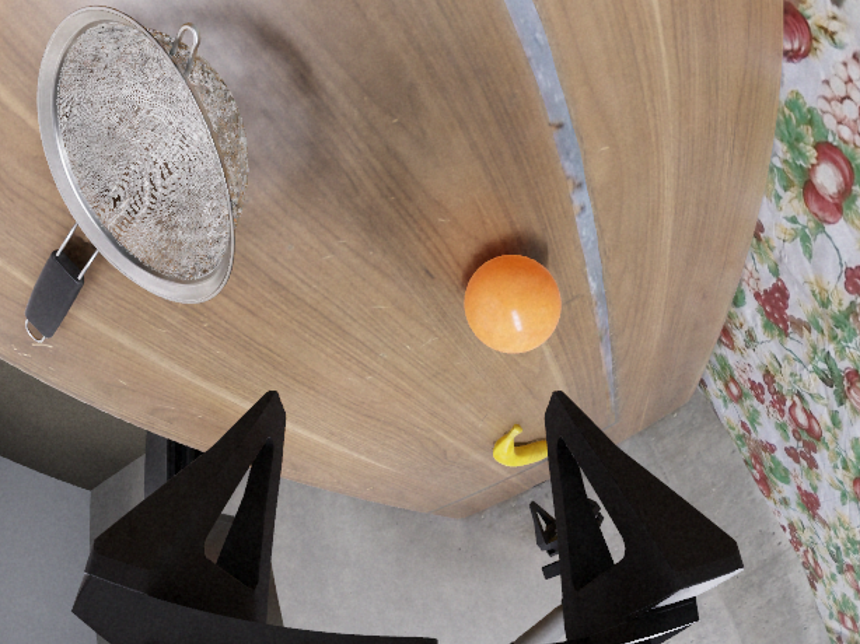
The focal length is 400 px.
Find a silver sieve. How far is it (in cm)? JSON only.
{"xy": [62, 290], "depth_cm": 18.2}
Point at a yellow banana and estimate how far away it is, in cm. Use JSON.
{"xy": [531, 451], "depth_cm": 67.0}
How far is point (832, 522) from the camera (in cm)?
38.9
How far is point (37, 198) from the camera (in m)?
0.153
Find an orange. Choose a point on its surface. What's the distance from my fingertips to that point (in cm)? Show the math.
Where the fingertips would meet: pixel (415, 404), depth ~ 12.8 cm
Orange: pixel (495, 300), depth ~ 27.1 cm
Forward = object depth - fingertip depth = 27.1 - 12.8 = 14.3 cm
Right of the fingertips ~ 5.4 cm
Down from the fingertips ~ -4.8 cm
Total distance = sqrt(forward**2 + right**2 + down**2) = sqrt(14.3**2 + 5.4**2 + (-4.8)**2) = 16.0 cm
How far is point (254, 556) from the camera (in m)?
0.102
